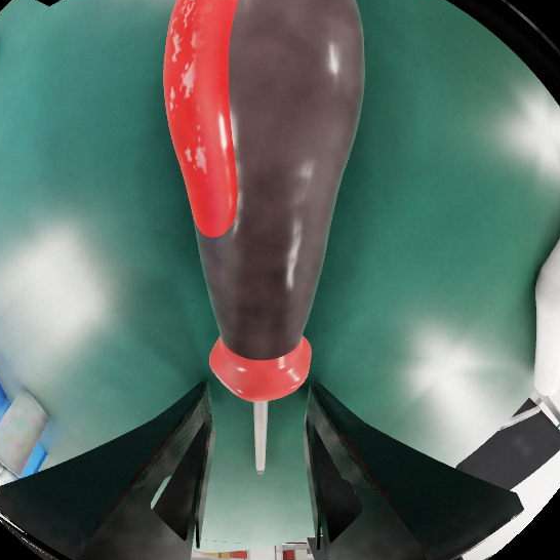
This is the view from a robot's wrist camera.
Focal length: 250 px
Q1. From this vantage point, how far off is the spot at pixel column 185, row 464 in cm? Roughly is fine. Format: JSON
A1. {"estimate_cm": 7}

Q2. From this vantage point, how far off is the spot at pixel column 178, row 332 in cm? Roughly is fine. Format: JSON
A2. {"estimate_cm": 8}

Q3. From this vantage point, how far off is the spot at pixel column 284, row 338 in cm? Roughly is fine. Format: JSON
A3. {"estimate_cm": 5}

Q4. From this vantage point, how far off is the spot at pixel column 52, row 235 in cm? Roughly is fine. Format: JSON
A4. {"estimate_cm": 6}

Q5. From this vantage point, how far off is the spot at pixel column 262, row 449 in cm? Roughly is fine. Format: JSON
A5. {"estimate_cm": 10}

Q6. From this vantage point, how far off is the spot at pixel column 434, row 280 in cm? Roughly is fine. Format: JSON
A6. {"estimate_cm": 8}

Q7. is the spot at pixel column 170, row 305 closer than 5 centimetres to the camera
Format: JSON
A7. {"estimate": false}

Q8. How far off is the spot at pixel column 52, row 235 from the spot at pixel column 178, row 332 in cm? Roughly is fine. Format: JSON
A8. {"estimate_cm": 5}

